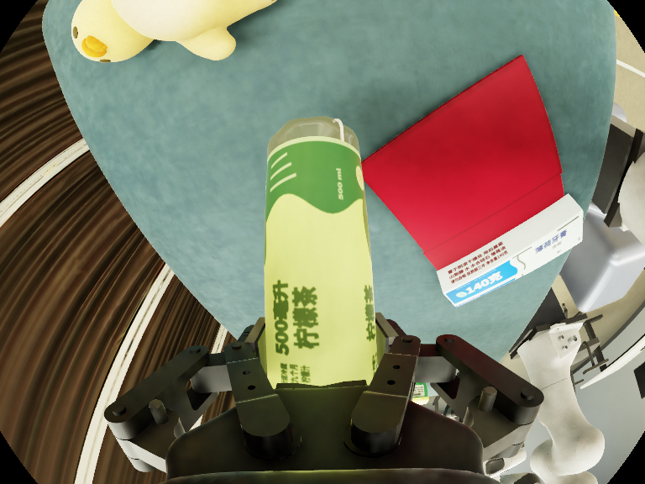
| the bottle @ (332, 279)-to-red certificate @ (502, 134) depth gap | 9cm |
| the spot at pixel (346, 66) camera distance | 19cm |
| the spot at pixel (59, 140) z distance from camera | 47cm |
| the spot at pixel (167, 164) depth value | 27cm |
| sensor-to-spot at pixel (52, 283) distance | 43cm |
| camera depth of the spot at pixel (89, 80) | 18cm |
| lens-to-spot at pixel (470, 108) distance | 19cm |
